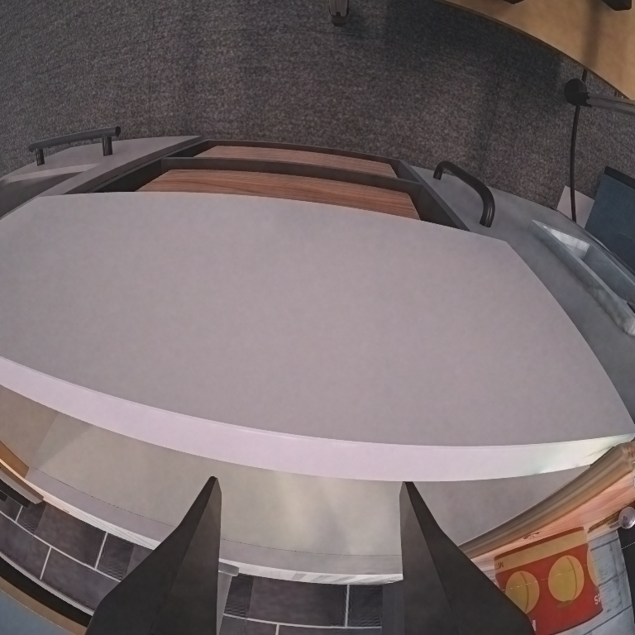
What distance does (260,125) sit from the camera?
1.484ft

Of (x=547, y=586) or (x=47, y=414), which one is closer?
(x=547, y=586)

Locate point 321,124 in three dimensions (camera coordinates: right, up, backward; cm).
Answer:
(0.6, 31.4, -44.8)

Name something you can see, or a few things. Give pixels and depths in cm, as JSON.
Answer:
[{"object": "oven door", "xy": [69, 169], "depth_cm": 28.4}]

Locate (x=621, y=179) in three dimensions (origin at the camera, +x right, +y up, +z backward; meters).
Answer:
(0.583, 0.264, -0.362)

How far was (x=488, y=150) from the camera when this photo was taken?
44.0cm

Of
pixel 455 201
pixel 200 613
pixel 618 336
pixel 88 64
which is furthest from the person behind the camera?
pixel 88 64

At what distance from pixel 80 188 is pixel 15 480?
10.60 inches

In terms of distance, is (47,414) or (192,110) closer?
(47,414)

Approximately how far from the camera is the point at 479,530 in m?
0.128

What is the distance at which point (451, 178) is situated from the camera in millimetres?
429

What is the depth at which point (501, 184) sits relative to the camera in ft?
1.555

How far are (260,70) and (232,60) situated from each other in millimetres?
51

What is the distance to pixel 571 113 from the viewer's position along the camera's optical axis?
35.7 cm

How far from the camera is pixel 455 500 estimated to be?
16.2 centimetres

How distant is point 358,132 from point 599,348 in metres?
0.463

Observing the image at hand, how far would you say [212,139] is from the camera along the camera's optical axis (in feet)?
1.536

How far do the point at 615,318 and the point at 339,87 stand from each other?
47.7cm
